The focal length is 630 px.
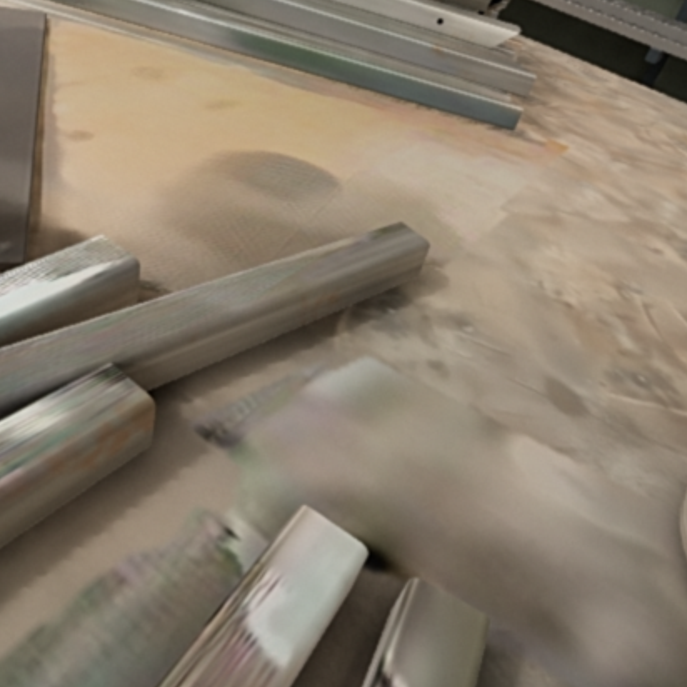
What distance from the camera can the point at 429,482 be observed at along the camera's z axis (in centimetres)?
15.2

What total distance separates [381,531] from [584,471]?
6.4 centimetres

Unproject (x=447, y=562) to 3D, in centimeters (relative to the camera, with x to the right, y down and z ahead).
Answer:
(2.2, 4.6, 13.7)

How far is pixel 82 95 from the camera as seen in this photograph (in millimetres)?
254

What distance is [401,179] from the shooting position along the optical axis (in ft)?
0.898

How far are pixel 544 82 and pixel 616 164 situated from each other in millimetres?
147

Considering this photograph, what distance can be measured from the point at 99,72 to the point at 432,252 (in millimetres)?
172

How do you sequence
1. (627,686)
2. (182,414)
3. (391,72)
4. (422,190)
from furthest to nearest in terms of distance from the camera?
(391,72) → (422,190) → (182,414) → (627,686)

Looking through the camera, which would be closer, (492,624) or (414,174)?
(492,624)

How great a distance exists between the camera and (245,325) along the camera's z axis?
160 millimetres

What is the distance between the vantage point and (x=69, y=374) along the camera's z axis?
0.129 metres

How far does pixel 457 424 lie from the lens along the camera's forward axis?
6.66 inches

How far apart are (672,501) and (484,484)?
0.180ft

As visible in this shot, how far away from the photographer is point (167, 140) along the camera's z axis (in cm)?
24.4

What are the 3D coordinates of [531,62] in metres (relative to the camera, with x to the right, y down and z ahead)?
(0.162, -0.242, 0.520)

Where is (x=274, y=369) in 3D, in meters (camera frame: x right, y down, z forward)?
(-0.018, 0.006, 0.167)

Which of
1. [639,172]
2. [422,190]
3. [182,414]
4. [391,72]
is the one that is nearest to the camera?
[182,414]

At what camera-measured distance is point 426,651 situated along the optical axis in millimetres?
105

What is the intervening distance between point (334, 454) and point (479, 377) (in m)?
0.057

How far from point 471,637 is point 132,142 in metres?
0.205

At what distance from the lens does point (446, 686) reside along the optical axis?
0.102m

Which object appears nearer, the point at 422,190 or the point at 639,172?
the point at 422,190

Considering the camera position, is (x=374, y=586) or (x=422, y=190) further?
(x=422, y=190)
